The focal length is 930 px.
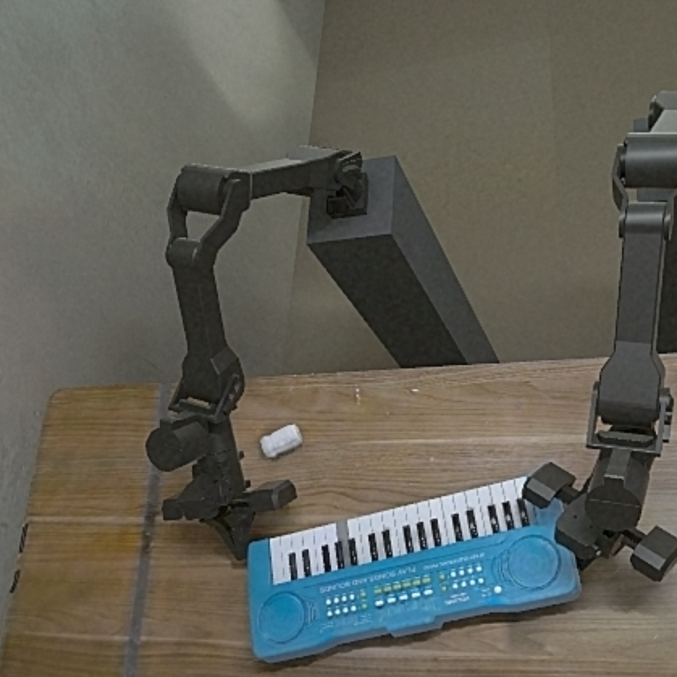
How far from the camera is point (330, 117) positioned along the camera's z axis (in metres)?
2.71

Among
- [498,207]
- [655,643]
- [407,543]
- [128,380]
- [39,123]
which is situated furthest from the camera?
[498,207]

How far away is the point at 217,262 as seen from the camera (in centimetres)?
213.4

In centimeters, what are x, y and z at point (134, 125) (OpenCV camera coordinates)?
(-39.2, -40.9, 185.1)

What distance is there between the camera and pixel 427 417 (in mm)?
1293

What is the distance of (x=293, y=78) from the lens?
2.62 m

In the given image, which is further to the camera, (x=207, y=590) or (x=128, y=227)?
(x=128, y=227)

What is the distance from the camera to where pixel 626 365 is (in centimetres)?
95.5

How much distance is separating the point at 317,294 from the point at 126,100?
81.6 centimetres

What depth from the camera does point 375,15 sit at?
2806 mm

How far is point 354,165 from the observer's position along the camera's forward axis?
1.39 metres

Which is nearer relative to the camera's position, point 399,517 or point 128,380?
point 399,517

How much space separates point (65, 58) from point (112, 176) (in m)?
0.22

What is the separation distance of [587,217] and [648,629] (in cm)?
140.0

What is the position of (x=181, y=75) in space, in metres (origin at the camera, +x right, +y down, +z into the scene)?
(-0.331, -0.556, 2.038)

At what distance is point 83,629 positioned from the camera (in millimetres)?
1346

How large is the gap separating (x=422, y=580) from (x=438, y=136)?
1650 mm
